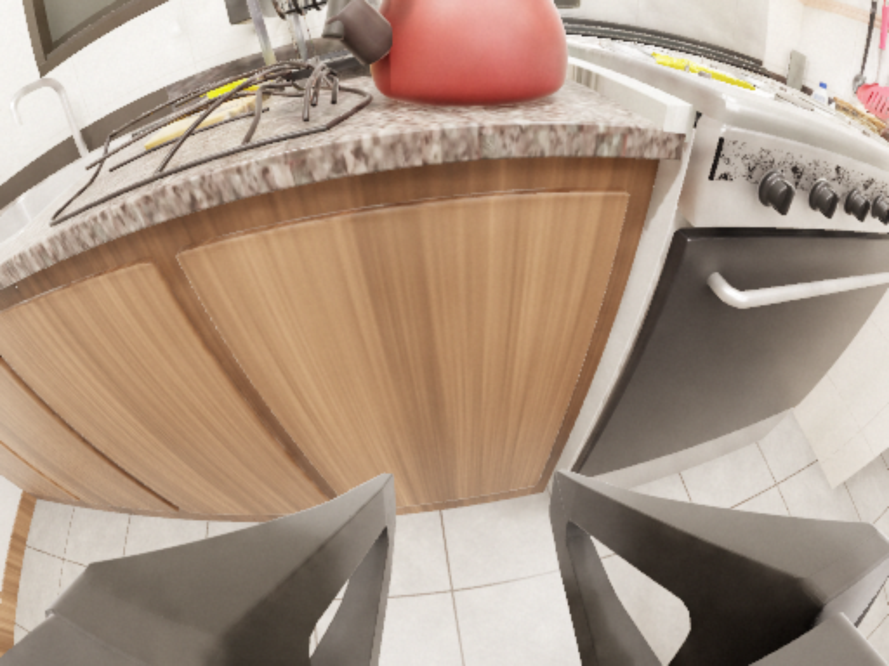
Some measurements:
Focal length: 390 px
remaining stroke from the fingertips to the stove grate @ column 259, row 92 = 26.3 centimetres
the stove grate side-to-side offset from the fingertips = 19.2 centimetres left
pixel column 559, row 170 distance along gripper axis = 24.5 centimetres
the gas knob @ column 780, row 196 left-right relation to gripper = right
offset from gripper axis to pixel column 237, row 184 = 16.2 centimetres left; 11.9 centimetres up
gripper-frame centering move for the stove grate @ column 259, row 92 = 19.2 centimetres left; 23.5 centimetres up
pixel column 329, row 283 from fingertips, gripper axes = 11.5 centimetres left; 3.6 centimetres up; 26.8 centimetres forward
